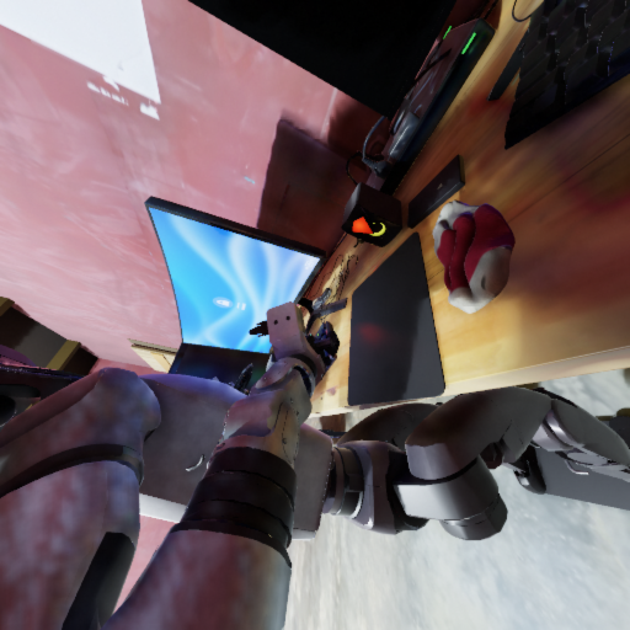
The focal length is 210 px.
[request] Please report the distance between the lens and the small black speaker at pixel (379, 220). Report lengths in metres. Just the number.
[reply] 0.388
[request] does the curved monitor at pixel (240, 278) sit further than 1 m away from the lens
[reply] no
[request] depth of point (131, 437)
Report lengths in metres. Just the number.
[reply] 0.151
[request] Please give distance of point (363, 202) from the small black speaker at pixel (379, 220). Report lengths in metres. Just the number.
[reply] 0.045
